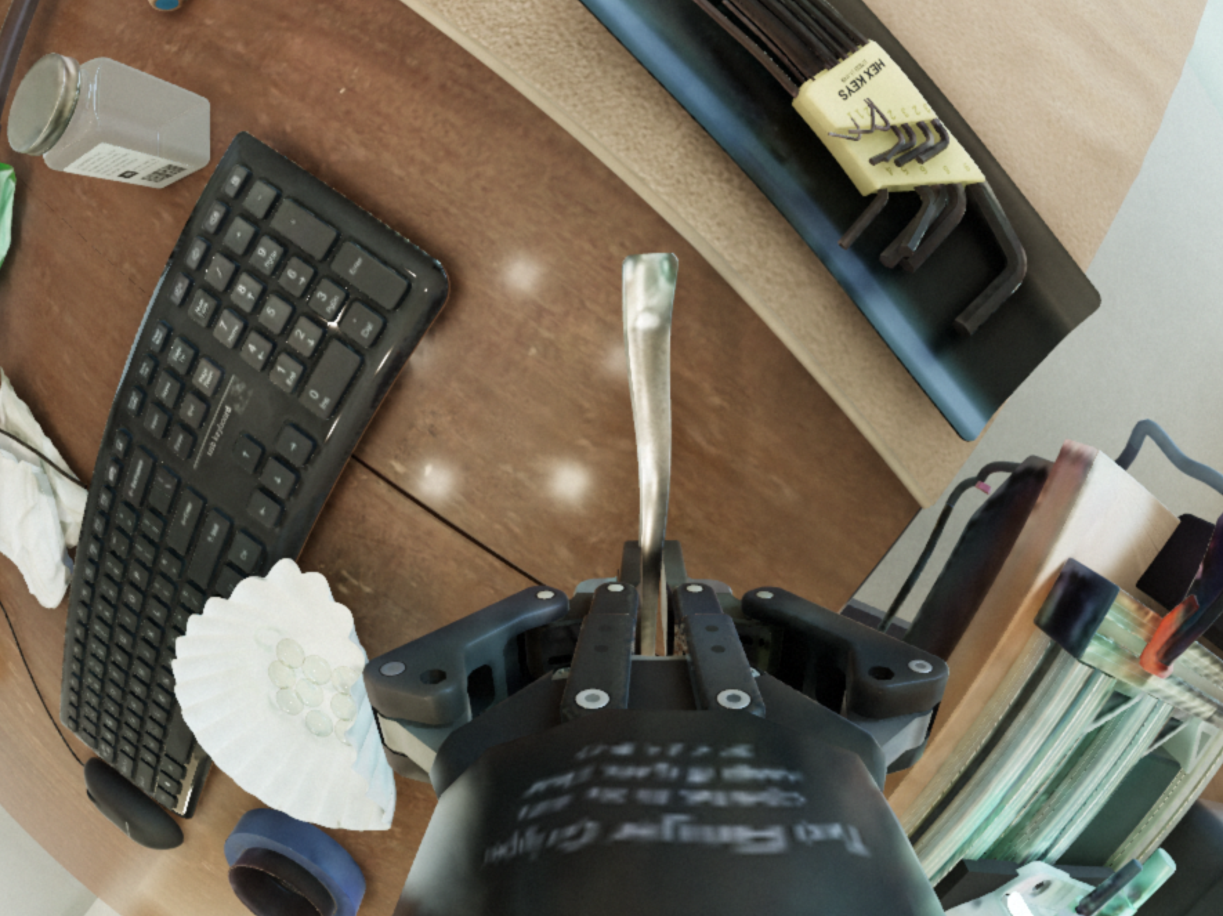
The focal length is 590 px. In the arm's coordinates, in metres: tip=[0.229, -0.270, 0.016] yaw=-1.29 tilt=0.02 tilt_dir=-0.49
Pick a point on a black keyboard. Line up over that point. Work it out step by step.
Black keyboard: pixel (292, 394)
Spot straight below the gripper: (647, 515)
Error right in the picture ≈ -0.159 m
Error up in the picture ≈ 0.062 m
Picture right, in the arm's axes = (cos(yaw), sin(yaw)) = (cos(-1.29), sin(-1.29)) = (0.277, -0.961)
Picture up, in the arm's axes = (-sin(yaw), cos(yaw)) = (0.961, 0.277)
Move = error right × picture right + error up × picture up = -0.159 × (0.277, -0.961) + 0.062 × (0.961, 0.277) = (0.016, 0.170) m
Target = tip + move = (0.229, -0.270) + (0.016, 0.170) = (0.245, -0.100) m
Distance to move = √(0.016² + 0.170²) = 0.171 m
Lined up before the move (within 0.02 m)? 0.171 ≥ 0.02, so no
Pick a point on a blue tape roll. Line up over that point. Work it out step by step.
Blue tape roll: pixel (339, 873)
Spot straight below the gripper: (647, 515)
Error right in the picture ≈ -0.207 m
Error up in the picture ≈ -0.250 m
Picture right, in the arm's axes = (cos(yaw), sin(yaw)) = (cos(-1.29), sin(-1.29)) = (0.277, -0.961)
Picture up, in the arm's axes = (-sin(yaw), cos(yaw)) = (0.961, 0.277)
Move = error right × picture right + error up × picture up = -0.207 × (0.277, -0.961) + (-0.250) × (0.961, 0.277) = (-0.298, 0.130) m
Target = tip + move = (0.229, -0.270) + (-0.298, 0.130) = (-0.069, -0.140) m
Distance to move = √((-0.298)² + 0.130²) = 0.325 m
Lined up before the move (within 0.02 m)? 0.325 ≥ 0.02, so no
